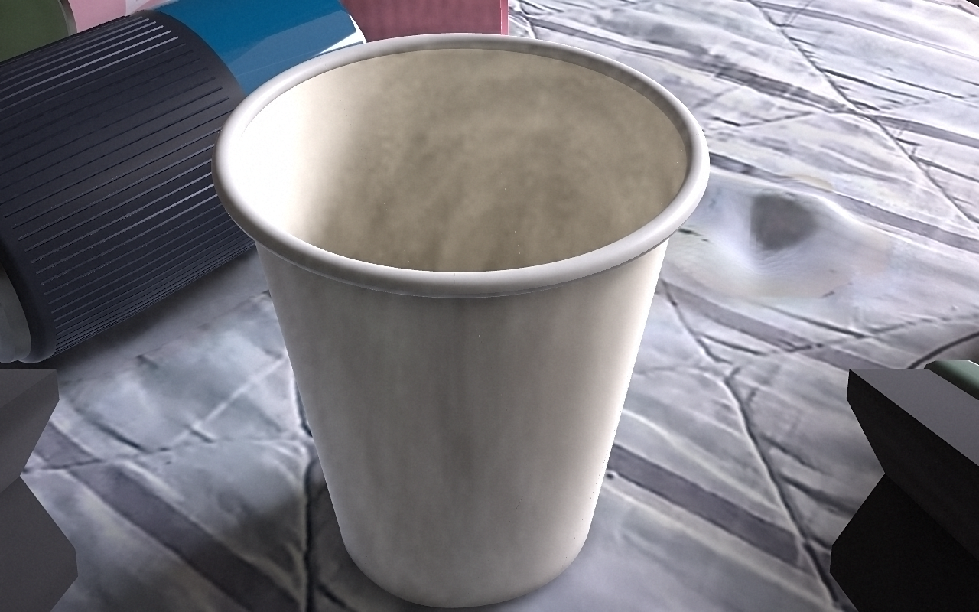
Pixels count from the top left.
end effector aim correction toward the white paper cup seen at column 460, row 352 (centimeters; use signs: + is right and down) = [0.0, -0.3]
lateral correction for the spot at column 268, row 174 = left
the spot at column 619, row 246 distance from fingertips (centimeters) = 3.1
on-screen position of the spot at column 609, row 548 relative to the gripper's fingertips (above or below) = below
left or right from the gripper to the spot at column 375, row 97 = left
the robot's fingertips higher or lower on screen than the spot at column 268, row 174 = lower
